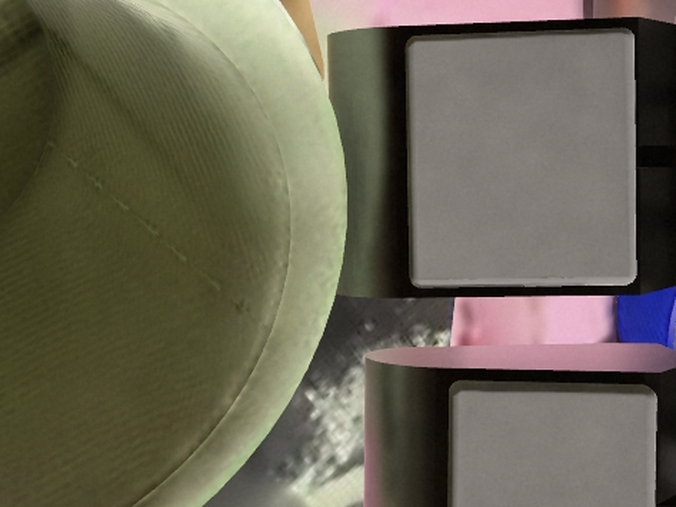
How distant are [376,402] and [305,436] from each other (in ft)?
0.388

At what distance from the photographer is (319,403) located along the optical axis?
24.1 cm

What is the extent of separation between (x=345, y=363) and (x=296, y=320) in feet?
0.373

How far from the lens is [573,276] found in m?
0.125

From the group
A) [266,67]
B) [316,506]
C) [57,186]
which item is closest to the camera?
[266,67]

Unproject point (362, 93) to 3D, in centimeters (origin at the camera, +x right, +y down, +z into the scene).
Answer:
(0.3, -1.7, 12.8)

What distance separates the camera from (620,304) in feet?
0.912

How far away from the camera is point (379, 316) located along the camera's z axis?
23.9 centimetres

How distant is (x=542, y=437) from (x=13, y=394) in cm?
6.2

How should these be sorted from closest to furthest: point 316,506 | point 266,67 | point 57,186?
point 266,67, point 57,186, point 316,506

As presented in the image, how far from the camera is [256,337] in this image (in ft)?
0.418

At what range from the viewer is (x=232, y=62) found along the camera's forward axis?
0.111 metres

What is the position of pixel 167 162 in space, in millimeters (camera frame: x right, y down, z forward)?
(-20, -11, 140)

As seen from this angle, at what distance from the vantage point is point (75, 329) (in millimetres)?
146

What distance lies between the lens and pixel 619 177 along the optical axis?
12.4 centimetres

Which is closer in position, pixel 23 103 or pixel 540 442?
pixel 540 442

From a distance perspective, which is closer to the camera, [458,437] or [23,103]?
[458,437]

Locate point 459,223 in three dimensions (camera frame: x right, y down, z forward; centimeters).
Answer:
(1.2, -0.3, 12.5)

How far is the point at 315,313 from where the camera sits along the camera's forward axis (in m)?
0.128

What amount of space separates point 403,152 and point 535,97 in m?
0.014

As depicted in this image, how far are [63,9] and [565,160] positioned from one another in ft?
0.205

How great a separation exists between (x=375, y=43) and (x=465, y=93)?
0.036ft

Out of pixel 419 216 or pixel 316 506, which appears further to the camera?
pixel 316 506
